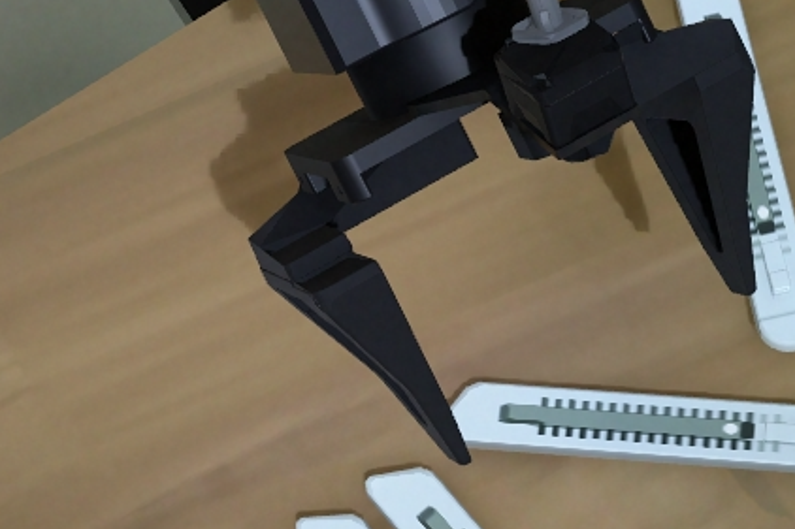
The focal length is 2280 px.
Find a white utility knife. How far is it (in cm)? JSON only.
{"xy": [590, 413], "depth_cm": 80.1}
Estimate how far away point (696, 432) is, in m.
0.794
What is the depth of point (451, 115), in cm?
62.9
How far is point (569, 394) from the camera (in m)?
0.804
